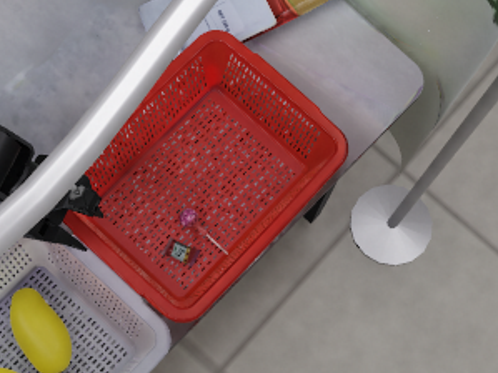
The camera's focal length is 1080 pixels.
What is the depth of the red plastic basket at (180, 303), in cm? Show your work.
Real size ≈ 35.5 cm
Edges: (114, 271), (287, 80)
Apparent size = √((287 − 114)² + (271 − 80)²) = 258 px
Distance from the camera = focal length × real size / apparent size = 1080 × 35.5 / 258 = 148.6 cm
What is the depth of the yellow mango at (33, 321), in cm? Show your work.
Real size ≈ 12.2 cm
Edges: (14, 293), (64, 369)
Apparent size = √((64 − 14)² + (369 − 293)²) = 91 px
Distance from the camera = focal length × real size / apparent size = 1080 × 12.2 / 91 = 144.8 cm
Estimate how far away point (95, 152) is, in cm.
43.9
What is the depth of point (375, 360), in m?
2.250
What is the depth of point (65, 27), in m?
1.600
